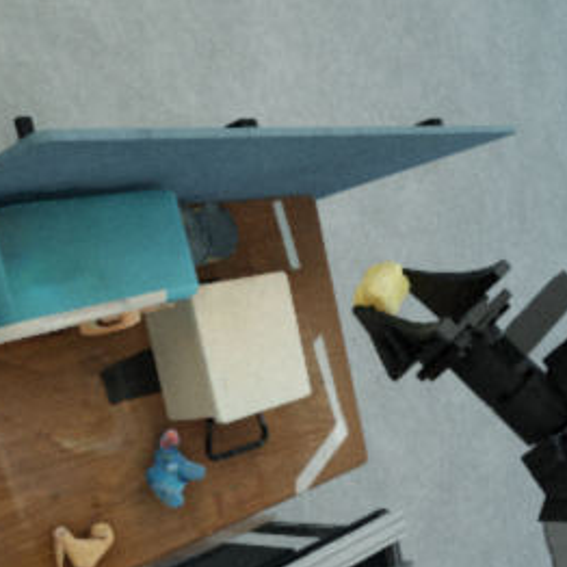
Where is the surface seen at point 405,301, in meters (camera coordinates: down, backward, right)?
(0.061, -2.397, 0.355)

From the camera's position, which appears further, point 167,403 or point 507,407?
point 167,403

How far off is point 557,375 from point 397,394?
5.355 feet

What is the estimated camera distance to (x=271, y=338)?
947mm

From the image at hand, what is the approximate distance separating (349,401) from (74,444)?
44.8cm

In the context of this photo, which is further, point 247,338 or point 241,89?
point 241,89

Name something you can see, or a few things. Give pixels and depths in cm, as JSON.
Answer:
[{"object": "white box", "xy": [226, 373], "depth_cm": 89.0}, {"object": "blue toy animal", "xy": [165, 477], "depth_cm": 87.8}]

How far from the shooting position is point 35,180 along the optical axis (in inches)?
27.35

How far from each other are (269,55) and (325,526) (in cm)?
128.4

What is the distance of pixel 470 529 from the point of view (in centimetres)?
245.5

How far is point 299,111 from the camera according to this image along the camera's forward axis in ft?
7.238

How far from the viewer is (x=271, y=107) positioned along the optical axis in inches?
84.07

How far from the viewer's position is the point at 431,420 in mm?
2399

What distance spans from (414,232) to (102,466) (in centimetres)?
173.7

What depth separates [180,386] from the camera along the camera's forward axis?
0.922 m

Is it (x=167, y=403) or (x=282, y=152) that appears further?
(x=167, y=403)

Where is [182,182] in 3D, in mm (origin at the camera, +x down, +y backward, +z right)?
(-98, -867, -102)

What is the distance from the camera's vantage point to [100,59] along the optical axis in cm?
179.8
